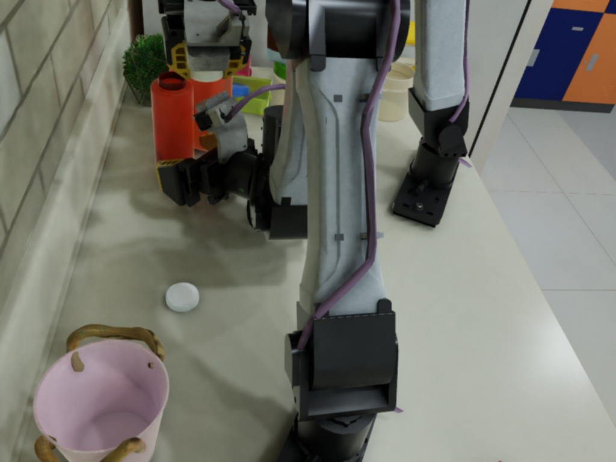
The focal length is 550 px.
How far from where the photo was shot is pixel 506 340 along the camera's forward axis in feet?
2.133

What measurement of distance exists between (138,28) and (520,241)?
167.9 centimetres

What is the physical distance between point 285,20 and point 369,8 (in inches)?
2.49

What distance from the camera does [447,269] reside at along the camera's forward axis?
0.728m

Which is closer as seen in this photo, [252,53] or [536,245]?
[252,53]

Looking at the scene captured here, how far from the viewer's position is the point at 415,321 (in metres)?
0.654

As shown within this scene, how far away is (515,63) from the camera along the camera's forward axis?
1227 mm

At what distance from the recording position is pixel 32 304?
0.522 metres

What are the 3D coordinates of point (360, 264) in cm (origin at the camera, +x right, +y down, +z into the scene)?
(4.0, 2.6, 42.6)

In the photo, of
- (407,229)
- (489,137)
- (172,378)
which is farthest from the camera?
(489,137)

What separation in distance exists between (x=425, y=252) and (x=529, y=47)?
0.704m

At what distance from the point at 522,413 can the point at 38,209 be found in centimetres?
54.3

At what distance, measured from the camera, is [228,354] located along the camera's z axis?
58.6 centimetres

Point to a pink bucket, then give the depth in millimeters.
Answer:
[110,399], 509 millimeters

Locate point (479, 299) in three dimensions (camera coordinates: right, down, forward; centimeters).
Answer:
(21.5, 8.6, 69.4)

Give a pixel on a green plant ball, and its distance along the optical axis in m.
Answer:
[145,60], 0.880 m

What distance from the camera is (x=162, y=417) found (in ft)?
1.719

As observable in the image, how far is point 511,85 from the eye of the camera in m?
1.263

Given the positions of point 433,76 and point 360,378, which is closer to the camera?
point 360,378
